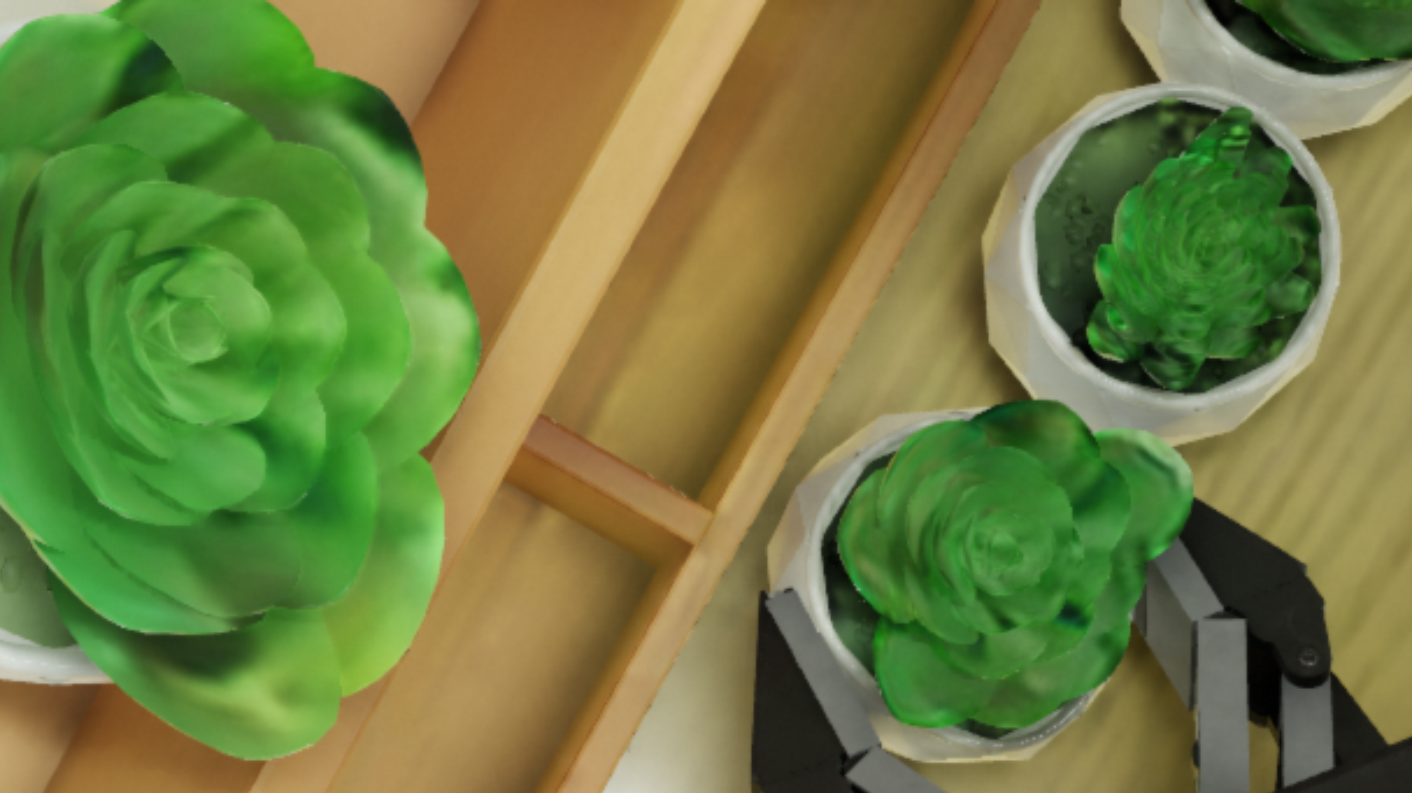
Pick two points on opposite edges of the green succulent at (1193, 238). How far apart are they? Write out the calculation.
Physical size: about 6.3 cm
Opposite edges: (1021, 382), (1304, 146)
Size in the image = sqrt((1304 - 1021)^2 + (382 - 146)^2) = 368 px
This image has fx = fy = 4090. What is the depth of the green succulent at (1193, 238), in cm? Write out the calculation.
Depth = focal length * physical size / size in the image = 4090 * 6.3 / 368 = 70.0 cm
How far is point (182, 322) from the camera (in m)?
0.342
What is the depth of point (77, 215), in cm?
33.4
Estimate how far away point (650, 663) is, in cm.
70.0
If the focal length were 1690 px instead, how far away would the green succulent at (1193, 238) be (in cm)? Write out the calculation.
Depth = focal length * physical size / size in the image = 1690 * 6.3 / 368 = 28.9 cm
